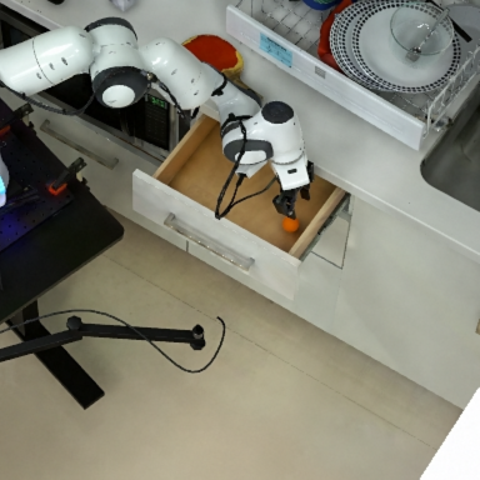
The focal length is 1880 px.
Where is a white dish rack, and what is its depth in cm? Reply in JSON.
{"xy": [385, 116], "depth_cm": 436.4}
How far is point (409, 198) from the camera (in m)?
4.36
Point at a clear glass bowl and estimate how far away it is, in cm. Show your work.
Position in the image: (414, 15)
Edge pixels: (389, 34), (453, 34)
Size in the image = 453 − 389 = 64 px
Physical size ≈ 15.6 cm
Distance = focal length × physical size ÷ size in the image = 1880 × 15.6 ÷ 64 = 458.2 cm
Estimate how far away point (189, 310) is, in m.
5.19
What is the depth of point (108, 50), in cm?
395.6
